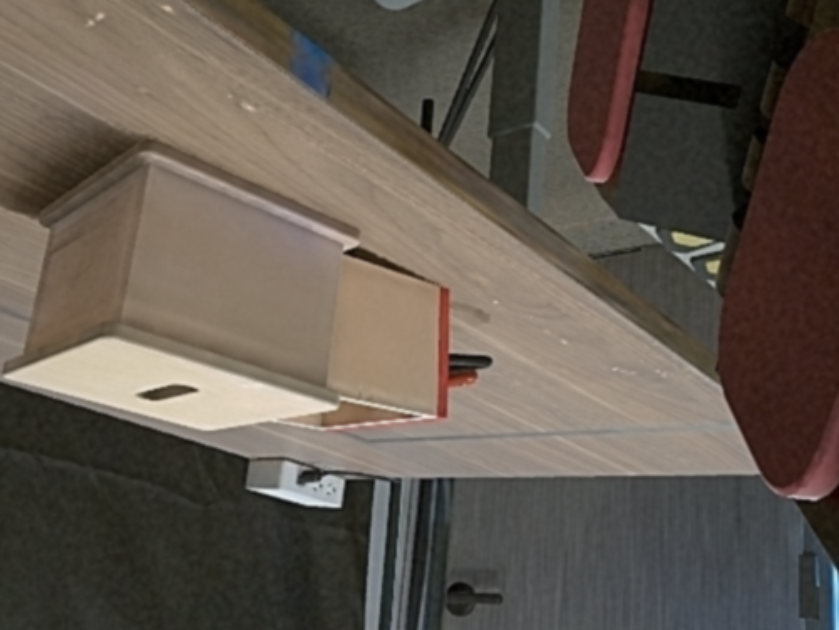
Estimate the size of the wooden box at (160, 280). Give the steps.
Physical size ≈ 18.7 cm
Edge pixels: (45, 250), (334, 326)
Size in the image = √((334 - 45)² + (326 - 250)²) = 299 px
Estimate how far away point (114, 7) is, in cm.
40.2
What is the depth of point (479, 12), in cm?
174.6
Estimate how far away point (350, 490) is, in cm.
154.6
